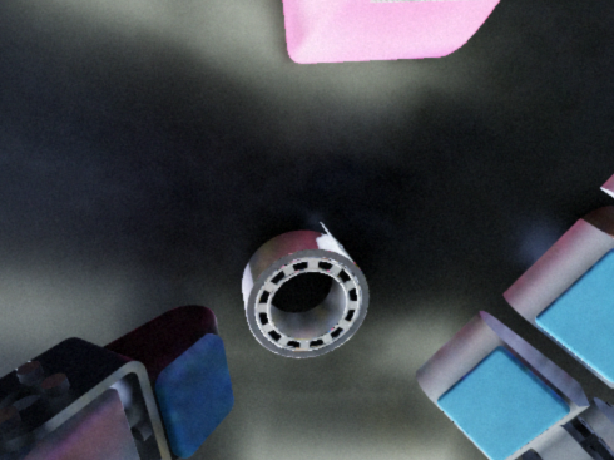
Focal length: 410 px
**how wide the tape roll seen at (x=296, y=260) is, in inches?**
1.5

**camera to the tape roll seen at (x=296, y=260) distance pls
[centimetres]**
12.4

